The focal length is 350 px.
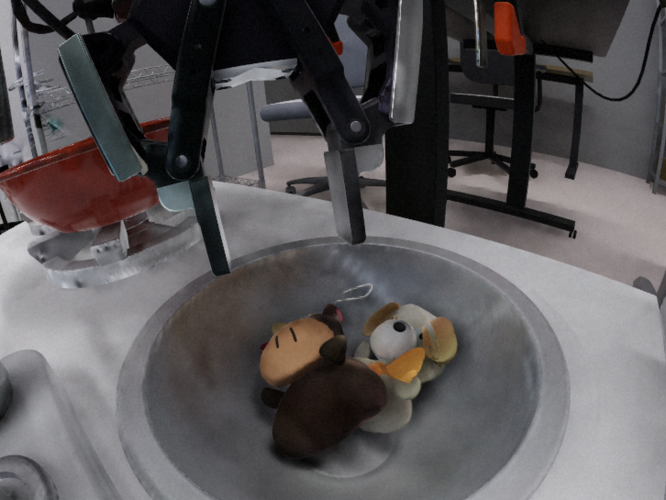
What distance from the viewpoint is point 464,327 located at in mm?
159

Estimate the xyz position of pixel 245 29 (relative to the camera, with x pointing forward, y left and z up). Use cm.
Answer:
(10.4, 2.9, 7.8)

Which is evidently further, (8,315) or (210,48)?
(8,315)

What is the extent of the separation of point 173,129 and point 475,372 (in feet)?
0.512

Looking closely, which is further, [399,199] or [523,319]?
[399,199]

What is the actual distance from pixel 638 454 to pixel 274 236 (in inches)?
7.91

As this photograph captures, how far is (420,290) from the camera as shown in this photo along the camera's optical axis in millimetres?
180

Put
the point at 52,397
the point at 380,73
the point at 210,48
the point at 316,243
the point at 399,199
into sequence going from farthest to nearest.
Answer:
the point at 399,199
the point at 316,243
the point at 380,73
the point at 210,48
the point at 52,397

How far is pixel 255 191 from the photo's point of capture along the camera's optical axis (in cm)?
29.6

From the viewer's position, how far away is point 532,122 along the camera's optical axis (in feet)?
3.671

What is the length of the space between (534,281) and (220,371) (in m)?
0.156

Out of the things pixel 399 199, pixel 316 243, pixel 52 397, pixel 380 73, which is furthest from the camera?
pixel 399 199

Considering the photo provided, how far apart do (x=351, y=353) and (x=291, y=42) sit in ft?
0.501

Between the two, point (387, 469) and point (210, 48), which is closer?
point (210, 48)

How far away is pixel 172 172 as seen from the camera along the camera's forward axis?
107 mm

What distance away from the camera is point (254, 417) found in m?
0.149

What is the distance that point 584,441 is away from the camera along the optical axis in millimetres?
71

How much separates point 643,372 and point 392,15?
0.163 m

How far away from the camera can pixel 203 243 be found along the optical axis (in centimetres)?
20.4

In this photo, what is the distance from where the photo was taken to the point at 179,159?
0.106m

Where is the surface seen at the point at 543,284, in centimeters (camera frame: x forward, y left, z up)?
(14.4, -9.9, -1.4)

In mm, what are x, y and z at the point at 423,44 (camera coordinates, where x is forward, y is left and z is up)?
(379, -115, 257)

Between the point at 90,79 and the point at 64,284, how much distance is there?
134 millimetres
